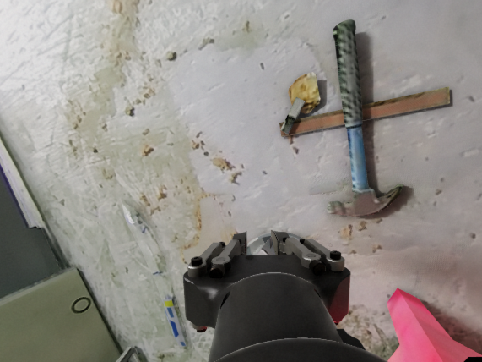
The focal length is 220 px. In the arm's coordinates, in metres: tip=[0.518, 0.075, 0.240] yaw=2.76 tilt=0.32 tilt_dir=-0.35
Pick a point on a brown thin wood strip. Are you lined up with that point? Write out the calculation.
Brown thin wood strip: pixel (415, 105)
Where the gripper would land: (283, 206)
Offset right in the picture ≈ 0.191 m
Offset up in the picture ≈ 0.151 m
Picture right, in the arm's axes = (cos(yaw), sin(yaw)) = (cos(2.76), sin(2.76)) = (-0.928, 0.372)
Picture up, in the arm's axes = (-sin(yaw), cos(yaw)) = (-0.372, -0.928)
Move = offset right × picture right + offset up × picture up = 0.191 × (-0.928, 0.372) + 0.151 × (-0.372, -0.928) = (-0.233, -0.069) m
Goal = tip + move = (0.518, 0.075) + (-0.233, -0.069) = (0.285, 0.006) m
Distance to move = √((-0.233)² + (-0.069)²) = 0.243 m
Lined up (within 0.02 m)? 0.243 ≥ 0.02, so no
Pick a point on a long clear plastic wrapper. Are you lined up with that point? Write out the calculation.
Long clear plastic wrapper: pixel (141, 233)
Where the gripper would land: (283, 206)
Offset right in the picture ≈ -0.320 m
Offset up in the picture ≈ -0.068 m
Picture right, in the arm's axes = (cos(yaw), sin(yaw)) = (cos(2.76), sin(2.76)) = (-0.928, 0.372)
Picture up, in the arm's axes = (-sin(yaw), cos(yaw)) = (-0.372, -0.928)
Move = offset right × picture right + offset up × picture up = -0.320 × (-0.928, 0.372) + (-0.068) × (-0.372, -0.928) = (0.322, -0.056) m
Goal = tip + move = (0.518, 0.075) + (0.322, -0.056) = (0.840, 0.019) m
Distance to move = √(0.322² + (-0.056)²) = 0.327 m
Lined up (within 0.02 m)? 0.327 ≥ 0.02, so no
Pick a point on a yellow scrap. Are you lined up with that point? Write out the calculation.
Yellow scrap: pixel (301, 87)
Where the gripper would land: (283, 206)
Offset right in the picture ≈ 0.032 m
Offset up in the picture ≈ 0.193 m
Picture right, in the arm's axes = (cos(yaw), sin(yaw)) = (cos(2.76), sin(2.76)) = (-0.928, 0.372)
Picture up, in the arm's axes = (-sin(yaw), cos(yaw)) = (-0.372, -0.928)
Move = offset right × picture right + offset up × picture up = 0.032 × (-0.928, 0.372) + 0.193 × (-0.372, -0.928) = (-0.101, -0.167) m
Goal = tip + move = (0.518, 0.075) + (-0.101, -0.167) = (0.417, -0.092) m
Distance to move = √((-0.101)² + (-0.167)²) = 0.195 m
Lined up (within 0.02 m)? 0.195 ≥ 0.02, so no
